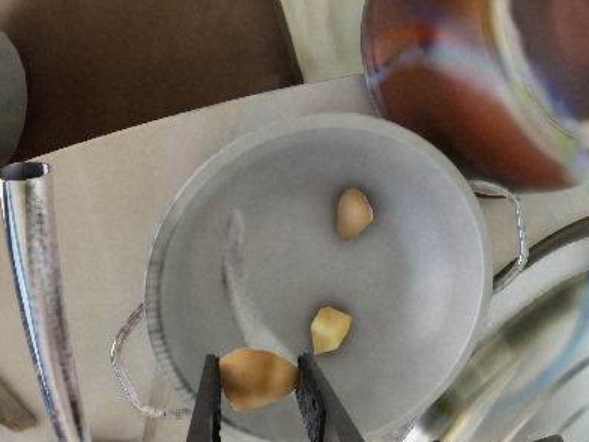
How far away does point (42,158) sit from the point where this was shot? Use centimeters. Digits only.
26.9
By how much does the camera's distance to point (253,346) exceed its distance to point (552,175)? Use centimeters. Digits only.
8.5
Distance of point (543,319) from the lens? Use centimeters. Digits only.
33.8
